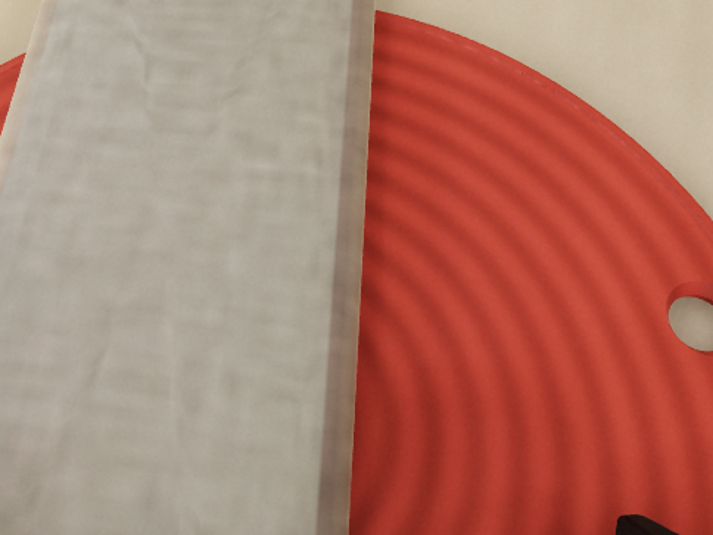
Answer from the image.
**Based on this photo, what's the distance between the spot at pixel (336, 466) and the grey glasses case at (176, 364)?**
24 mm

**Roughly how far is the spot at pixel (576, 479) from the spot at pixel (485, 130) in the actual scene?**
63 mm

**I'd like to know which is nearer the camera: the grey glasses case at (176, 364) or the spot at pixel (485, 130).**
the grey glasses case at (176, 364)

